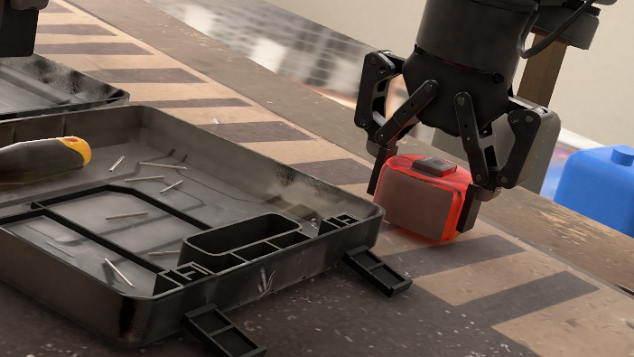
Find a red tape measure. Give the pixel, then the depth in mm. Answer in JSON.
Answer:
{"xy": [429, 199], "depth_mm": 829}

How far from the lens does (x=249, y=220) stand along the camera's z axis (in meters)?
0.718

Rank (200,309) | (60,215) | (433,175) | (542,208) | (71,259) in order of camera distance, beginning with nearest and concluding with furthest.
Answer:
(200,309)
(71,259)
(60,215)
(433,175)
(542,208)

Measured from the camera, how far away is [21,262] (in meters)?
0.614

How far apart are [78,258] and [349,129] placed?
477 millimetres

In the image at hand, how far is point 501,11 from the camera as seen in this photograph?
782 millimetres

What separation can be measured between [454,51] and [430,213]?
119 mm

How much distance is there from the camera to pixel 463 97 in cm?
81.6

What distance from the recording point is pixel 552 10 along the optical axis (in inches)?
33.76

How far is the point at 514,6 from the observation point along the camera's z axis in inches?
30.82

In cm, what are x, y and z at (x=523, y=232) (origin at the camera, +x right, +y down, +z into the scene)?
(16.7, 4.4, 94.4)

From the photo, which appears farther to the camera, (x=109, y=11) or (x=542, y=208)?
(x=109, y=11)

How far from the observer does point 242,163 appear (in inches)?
33.44

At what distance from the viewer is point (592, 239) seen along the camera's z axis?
0.972m

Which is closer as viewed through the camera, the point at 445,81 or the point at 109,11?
the point at 445,81

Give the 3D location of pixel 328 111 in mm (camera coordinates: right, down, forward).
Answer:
(11, -66, 1147)

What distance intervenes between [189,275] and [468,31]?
0.282m

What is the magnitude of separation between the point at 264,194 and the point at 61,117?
6.03 inches
